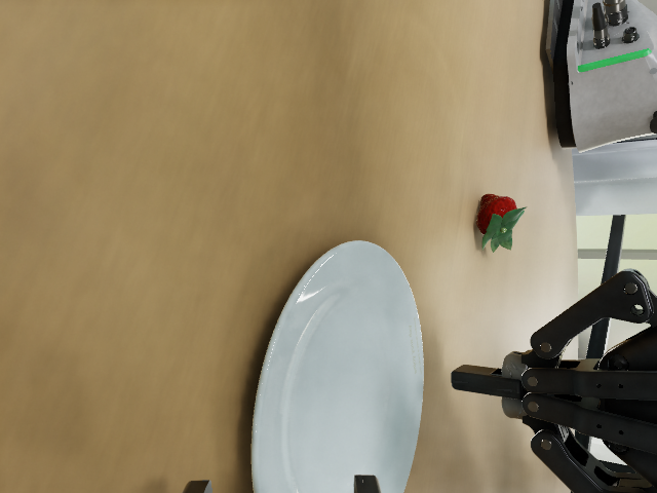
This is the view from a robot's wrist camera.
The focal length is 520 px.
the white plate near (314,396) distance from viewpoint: 22.7 cm
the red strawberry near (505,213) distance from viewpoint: 40.4 cm
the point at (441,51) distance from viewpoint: 36.2 cm
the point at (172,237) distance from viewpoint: 16.7 cm
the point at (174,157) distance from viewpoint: 16.8 cm
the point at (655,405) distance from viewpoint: 23.4 cm
